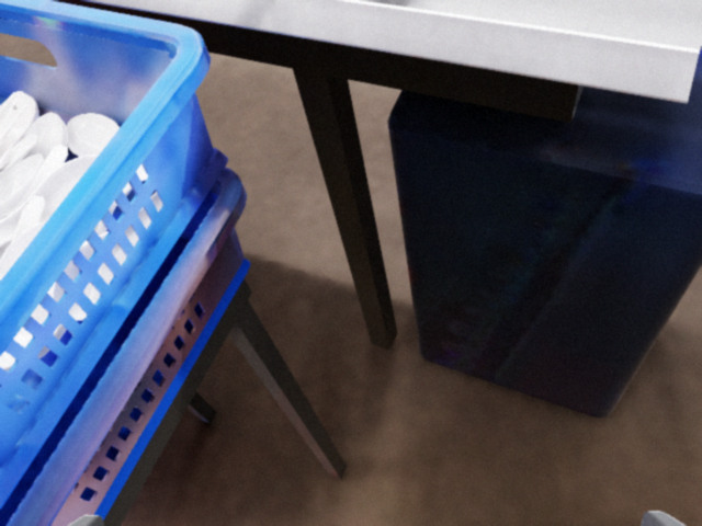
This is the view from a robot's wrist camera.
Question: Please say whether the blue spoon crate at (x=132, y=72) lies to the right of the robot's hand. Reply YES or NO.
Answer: NO

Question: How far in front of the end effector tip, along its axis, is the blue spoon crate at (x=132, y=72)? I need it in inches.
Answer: Approximately 15.7 in.

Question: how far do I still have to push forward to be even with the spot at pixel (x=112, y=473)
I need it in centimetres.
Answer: 29.9 cm more.

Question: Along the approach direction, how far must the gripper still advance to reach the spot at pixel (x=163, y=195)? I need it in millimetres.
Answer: About 352 mm.

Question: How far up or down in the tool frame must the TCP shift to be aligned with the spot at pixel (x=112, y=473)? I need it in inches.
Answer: It's 9.5 in down in the gripper's frame.

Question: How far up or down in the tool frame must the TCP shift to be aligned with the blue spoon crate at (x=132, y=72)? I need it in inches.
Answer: The gripper should go 1.7 in up.

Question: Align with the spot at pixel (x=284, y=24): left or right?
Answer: Left, no doubt.

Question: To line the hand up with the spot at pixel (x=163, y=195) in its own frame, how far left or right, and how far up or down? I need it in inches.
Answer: Shift 5.7 in left and 1.5 in down.

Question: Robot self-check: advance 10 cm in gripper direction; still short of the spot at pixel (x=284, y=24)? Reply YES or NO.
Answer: YES

